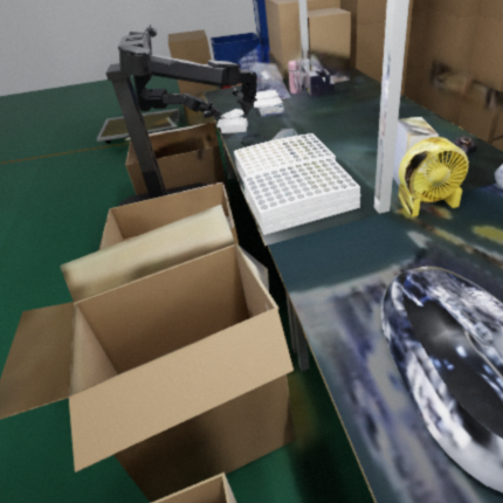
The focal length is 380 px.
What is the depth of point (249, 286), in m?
1.31
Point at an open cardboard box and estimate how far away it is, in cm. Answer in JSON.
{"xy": [152, 309], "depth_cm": 130.6}
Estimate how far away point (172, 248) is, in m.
1.32
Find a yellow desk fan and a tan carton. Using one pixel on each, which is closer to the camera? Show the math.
Yellow desk fan: at (414, 165), depth ≈ 133.3 cm
Tan carton: at (322, 43), depth ≈ 260.5 cm
Compare the depths: 133.3 < 260.5
Closer to the camera: yellow desk fan
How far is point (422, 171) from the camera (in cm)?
139.0
